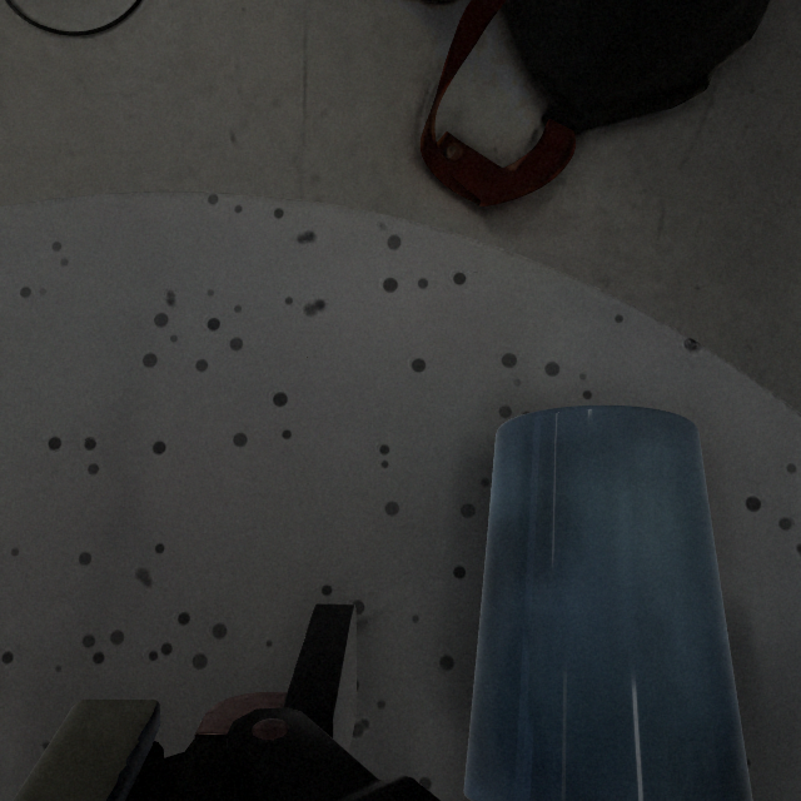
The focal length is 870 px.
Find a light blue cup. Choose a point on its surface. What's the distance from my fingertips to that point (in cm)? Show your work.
Where the fingertips would meet: pixel (577, 619), depth ≈ 16.5 cm
Light blue cup: pixel (586, 487), depth ≈ 14.6 cm
Forward = object depth − fingertip depth = 14.6 − 16.5 = -1.9 cm
Right of the fingertips ≈ -0.2 cm
Down from the fingertips ≈ -2.7 cm
Straight-line distance = √(forward² + right² + down²) = √((-1.9)² + (-0.2)² + (-2.7)²) = 3.3 cm
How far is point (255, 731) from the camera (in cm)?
10.8
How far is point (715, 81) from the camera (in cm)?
82.1
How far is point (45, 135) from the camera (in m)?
0.835
